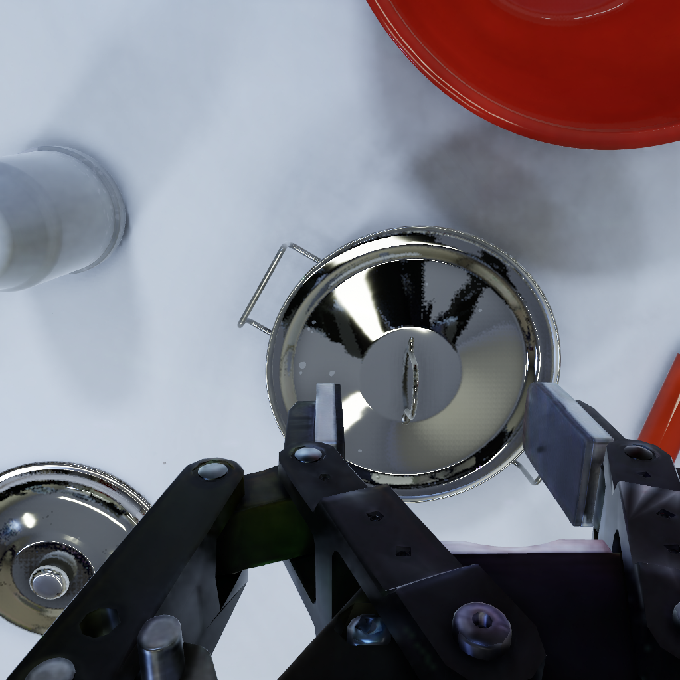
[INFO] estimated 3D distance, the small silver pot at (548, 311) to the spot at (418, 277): 4.5 centimeters.
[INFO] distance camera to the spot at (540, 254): 23.6 centimeters.
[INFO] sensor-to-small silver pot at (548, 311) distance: 20.2 centimeters.
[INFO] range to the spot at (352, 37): 21.0 centimeters.
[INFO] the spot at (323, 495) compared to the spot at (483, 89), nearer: The spot at (323, 495).
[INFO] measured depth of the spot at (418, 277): 19.9 centimeters.
